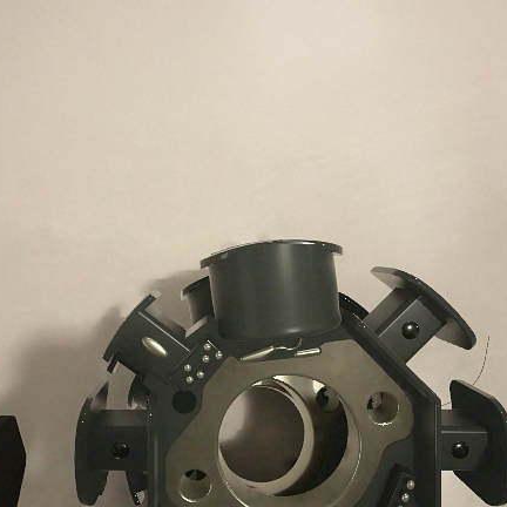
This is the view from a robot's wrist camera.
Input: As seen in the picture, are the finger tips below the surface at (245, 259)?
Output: Yes.
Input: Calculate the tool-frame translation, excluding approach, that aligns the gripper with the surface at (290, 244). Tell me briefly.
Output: It needs 0.004m right and 0.040m up.
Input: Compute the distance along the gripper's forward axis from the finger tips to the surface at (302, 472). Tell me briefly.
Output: 0.012m along the approach axis.
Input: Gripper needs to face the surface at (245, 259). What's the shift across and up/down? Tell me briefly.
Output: Slide 0.004m left and 0.037m up.
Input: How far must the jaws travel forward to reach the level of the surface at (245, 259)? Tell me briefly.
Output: The surface at (245, 259) is 0.010m ahead.
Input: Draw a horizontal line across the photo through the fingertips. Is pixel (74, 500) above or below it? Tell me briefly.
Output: In the photo, pixel (74, 500) is below the fingertips.
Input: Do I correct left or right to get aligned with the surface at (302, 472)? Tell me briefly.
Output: Easy: right.
